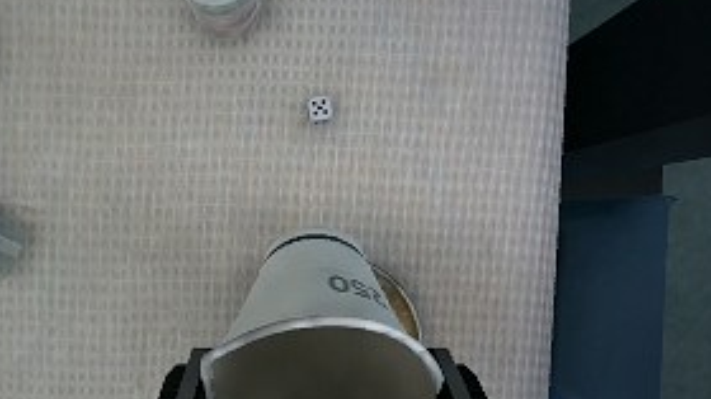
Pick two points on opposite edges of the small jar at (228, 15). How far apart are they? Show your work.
True span ~ 4.5 cm
Opposite edges: (201, 24), (261, 6)
Span in pixels = sqrt((261 - 201)**2 + (24 - 6)**2) = 63 px
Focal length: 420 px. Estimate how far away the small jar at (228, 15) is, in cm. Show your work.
Distance = focal length * true span / span in pixels = 420 * 4.5 / 63 = 30.0 cm
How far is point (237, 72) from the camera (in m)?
0.314
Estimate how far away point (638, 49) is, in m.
0.426
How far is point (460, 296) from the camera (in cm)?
32.4
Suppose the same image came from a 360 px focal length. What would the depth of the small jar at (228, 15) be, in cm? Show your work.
Distance = focal length * true span / span in pixels = 360 * 4.5 / 63 = 25.7 cm
